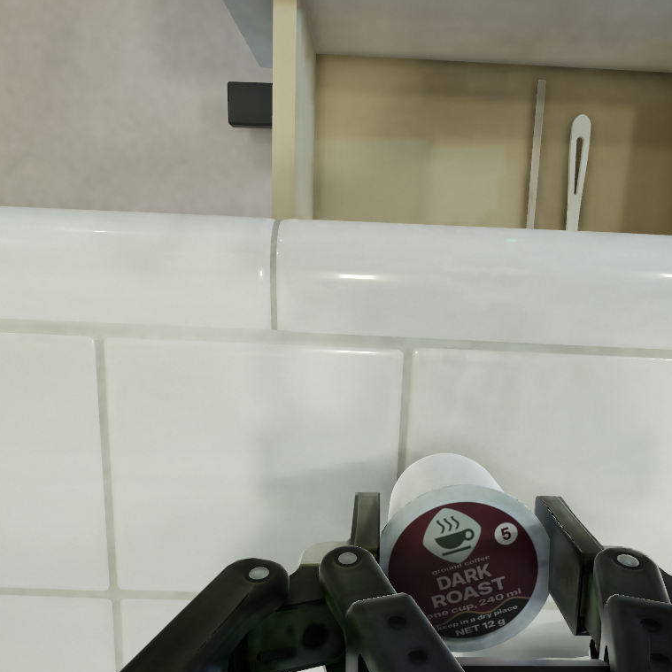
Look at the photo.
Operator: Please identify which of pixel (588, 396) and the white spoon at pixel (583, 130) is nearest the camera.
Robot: pixel (588, 396)
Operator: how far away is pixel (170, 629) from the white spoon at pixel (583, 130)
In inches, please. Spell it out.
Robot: fifteen inches
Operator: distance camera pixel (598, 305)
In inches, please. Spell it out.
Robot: eight inches
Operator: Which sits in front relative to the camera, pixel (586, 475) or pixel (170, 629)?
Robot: pixel (170, 629)
